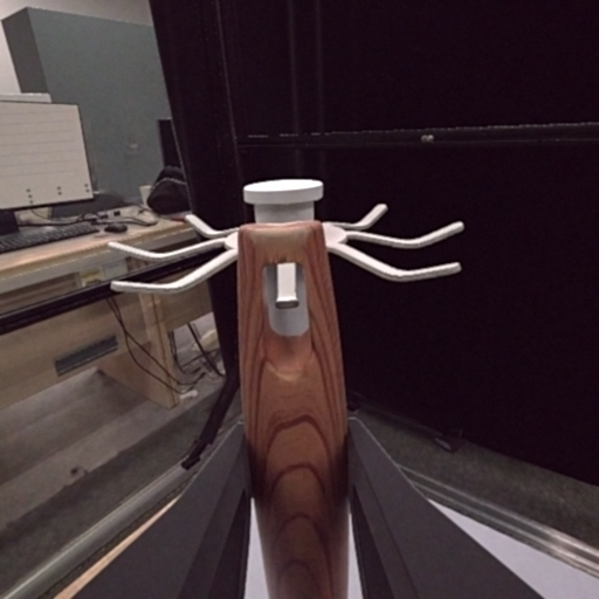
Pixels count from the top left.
Pointing the fingers straight at the white hook stand at <337, 245> calls for a shift of 0.5 inches to the right and 1.4 inches up.
The forward offset of the white hook stand at <337, 245> from the gripper's fingertips along the gripper's axis is 1.6 inches.
